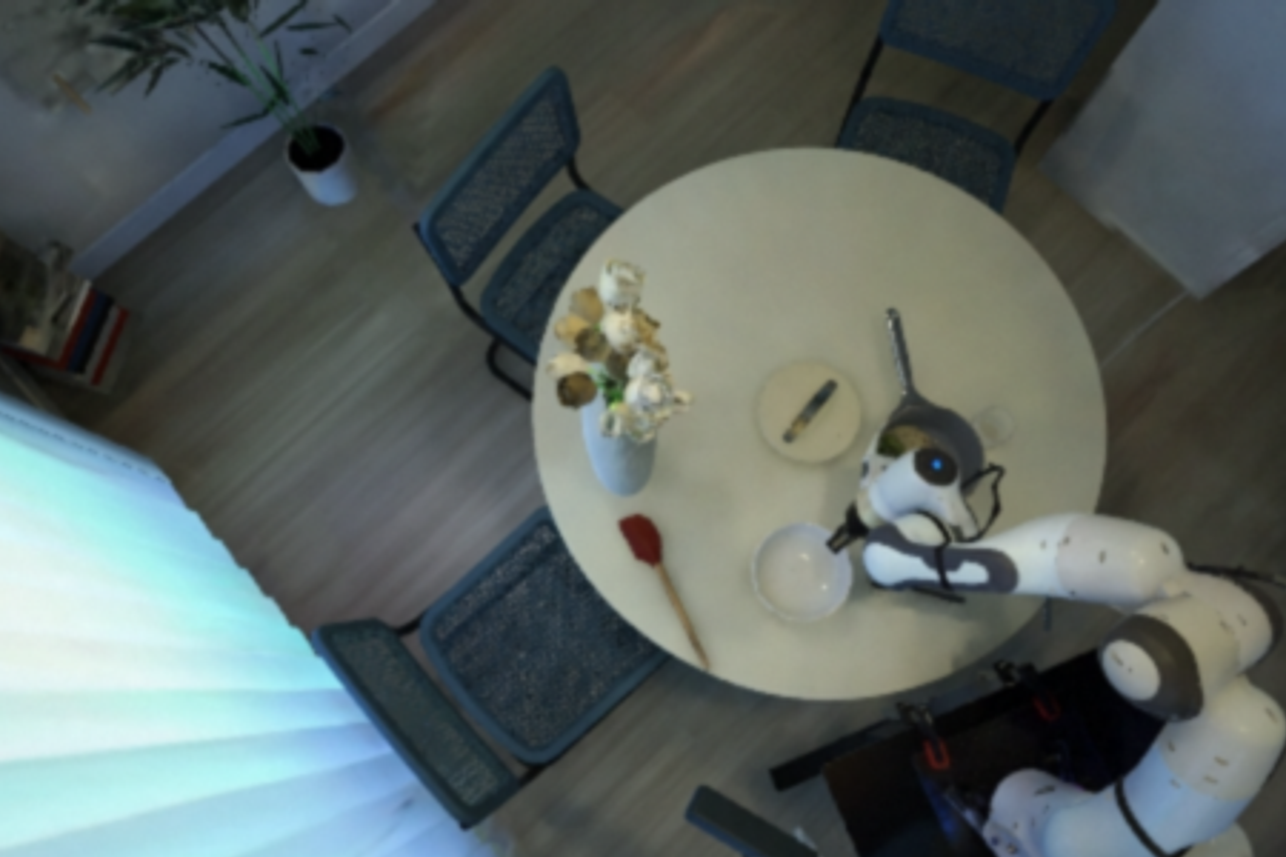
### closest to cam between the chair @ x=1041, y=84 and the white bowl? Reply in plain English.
Comparing how far the chair @ x=1041, y=84 and the white bowl are from the camera, the nearer is the white bowl.

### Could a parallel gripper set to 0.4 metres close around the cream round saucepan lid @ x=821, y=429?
Yes.

